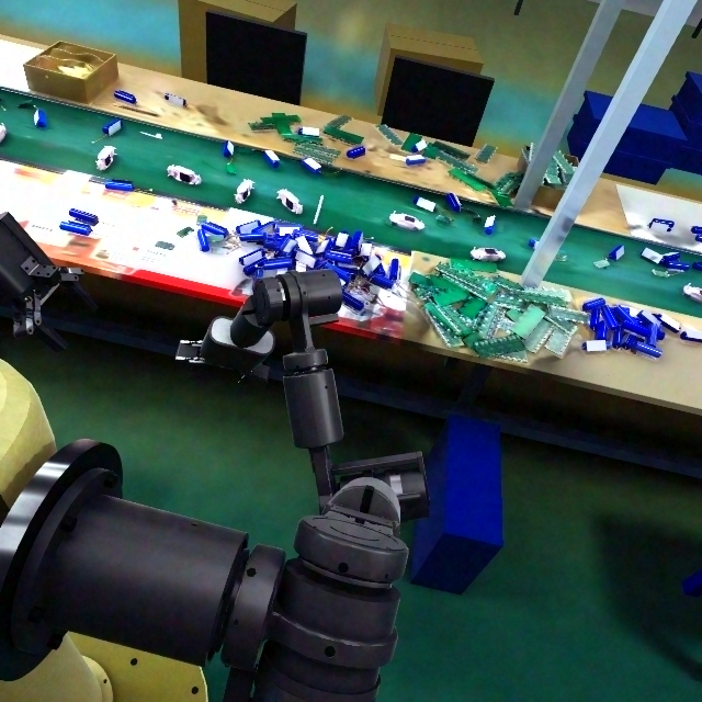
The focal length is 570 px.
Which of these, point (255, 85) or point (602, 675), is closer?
point (602, 675)

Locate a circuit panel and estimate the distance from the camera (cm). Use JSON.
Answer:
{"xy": [456, 340], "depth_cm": 127.7}

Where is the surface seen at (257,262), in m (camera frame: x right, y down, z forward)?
(-0.215, -0.203, 1.317)

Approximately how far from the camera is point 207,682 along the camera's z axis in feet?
4.615

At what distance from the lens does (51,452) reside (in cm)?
43.2

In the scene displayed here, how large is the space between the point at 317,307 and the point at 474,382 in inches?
44.00

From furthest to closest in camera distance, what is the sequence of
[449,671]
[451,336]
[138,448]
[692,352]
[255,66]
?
[255,66] → [138,448] → [449,671] → [692,352] → [451,336]

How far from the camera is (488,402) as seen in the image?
2.169m

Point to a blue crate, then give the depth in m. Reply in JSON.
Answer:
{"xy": [465, 459], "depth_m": 1.562}

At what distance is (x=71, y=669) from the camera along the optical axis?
2.721 feet

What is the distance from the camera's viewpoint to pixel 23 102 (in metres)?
1.630

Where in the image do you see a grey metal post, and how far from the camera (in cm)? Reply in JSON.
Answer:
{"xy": [650, 57], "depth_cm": 104.7}

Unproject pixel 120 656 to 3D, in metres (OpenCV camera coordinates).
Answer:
(-0.445, 0.589, 1.106)

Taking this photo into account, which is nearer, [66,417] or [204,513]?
[204,513]

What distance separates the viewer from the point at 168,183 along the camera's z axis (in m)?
1.505

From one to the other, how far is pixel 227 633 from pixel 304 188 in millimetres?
1377

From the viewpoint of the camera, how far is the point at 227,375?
2.046 metres

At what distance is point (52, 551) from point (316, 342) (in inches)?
73.21

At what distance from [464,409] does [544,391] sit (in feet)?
1.863

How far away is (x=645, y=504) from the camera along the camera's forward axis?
1.977m
